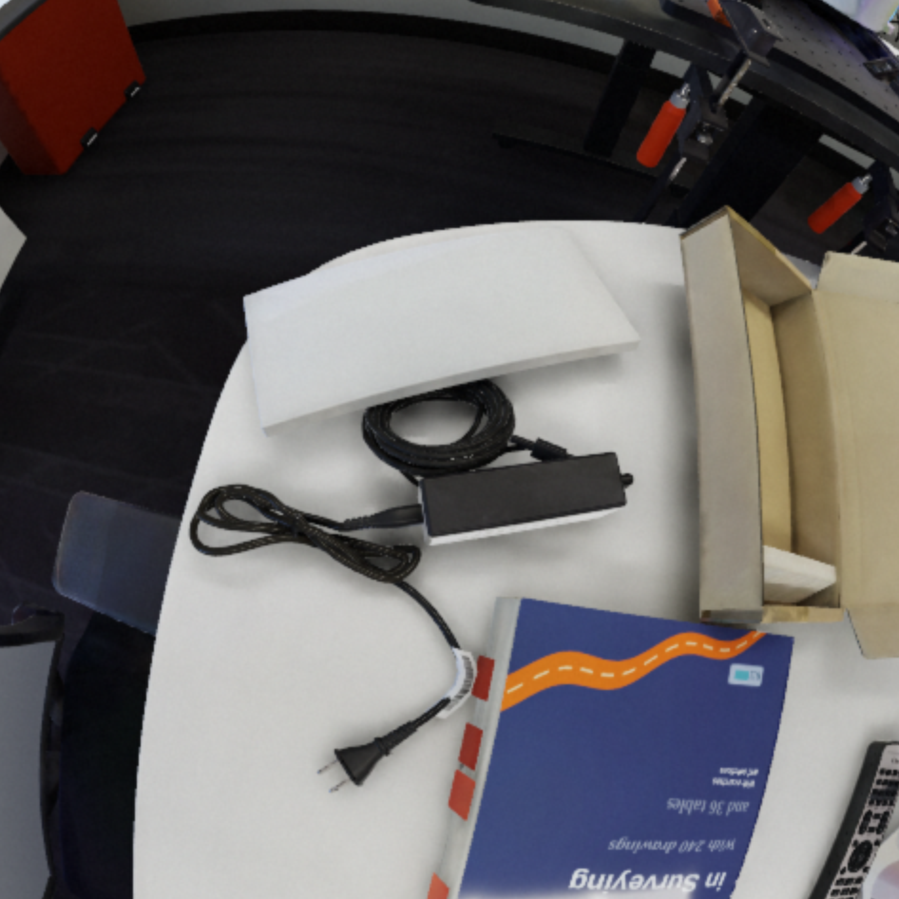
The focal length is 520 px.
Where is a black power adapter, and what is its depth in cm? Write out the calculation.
Position in the image: (590, 478)
Opposite edges: (344, 523), (632, 481)
Apparent span = √((632 − 344)² + (523 − 481)²) = 291 px
Actual span ≈ 15.8 cm
Distance from the camera = focal length × actual span ÷ apparent span = 520 × 15.8 ÷ 291 = 28.2 cm
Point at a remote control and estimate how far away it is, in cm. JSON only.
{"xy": [852, 850], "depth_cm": 26.2}
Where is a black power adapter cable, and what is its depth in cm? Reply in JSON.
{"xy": [390, 455], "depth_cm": 27.5}
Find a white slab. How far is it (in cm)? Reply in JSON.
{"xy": [434, 316], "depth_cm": 30.3}
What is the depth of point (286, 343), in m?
0.29
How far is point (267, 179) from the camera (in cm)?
119.9
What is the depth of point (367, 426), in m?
0.28
